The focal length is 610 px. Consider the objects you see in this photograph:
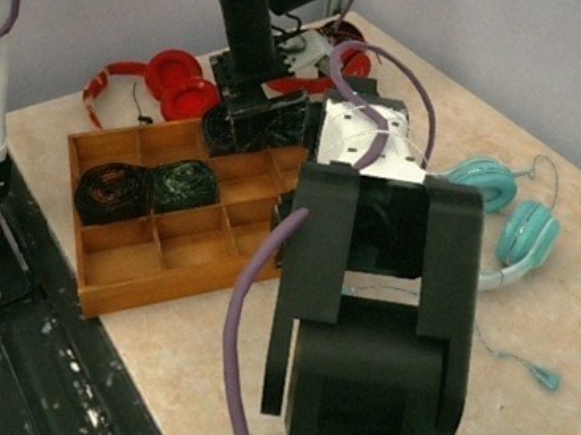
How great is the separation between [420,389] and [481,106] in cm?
82.6

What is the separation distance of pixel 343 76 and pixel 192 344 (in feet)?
1.087

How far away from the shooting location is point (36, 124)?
90.7 cm

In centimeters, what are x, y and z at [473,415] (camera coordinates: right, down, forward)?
(18.9, 20.3, 65.5)

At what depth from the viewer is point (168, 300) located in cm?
71.8

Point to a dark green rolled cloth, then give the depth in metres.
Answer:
(175, 177), 0.758 metres

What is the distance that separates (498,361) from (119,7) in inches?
30.32

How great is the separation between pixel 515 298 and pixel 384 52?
0.357 metres

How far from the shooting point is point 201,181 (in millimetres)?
760

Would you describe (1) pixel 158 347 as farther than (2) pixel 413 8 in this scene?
No

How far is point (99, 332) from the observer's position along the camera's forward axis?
68.9 cm

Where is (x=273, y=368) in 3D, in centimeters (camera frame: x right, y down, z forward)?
(-0.8, 6.8, 28.6)

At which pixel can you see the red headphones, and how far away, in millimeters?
(171, 79), 954 millimeters

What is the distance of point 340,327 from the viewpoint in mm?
293

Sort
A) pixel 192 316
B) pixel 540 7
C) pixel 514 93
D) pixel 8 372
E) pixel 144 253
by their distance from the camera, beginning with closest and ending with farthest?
pixel 8 372 → pixel 192 316 → pixel 144 253 → pixel 540 7 → pixel 514 93

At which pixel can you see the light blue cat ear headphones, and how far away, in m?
(524, 250), 0.744 m

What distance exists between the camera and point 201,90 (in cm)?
90.4

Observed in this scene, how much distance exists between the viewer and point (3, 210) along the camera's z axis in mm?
842

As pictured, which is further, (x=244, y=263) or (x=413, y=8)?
(x=413, y=8)

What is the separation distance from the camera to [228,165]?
0.829 metres
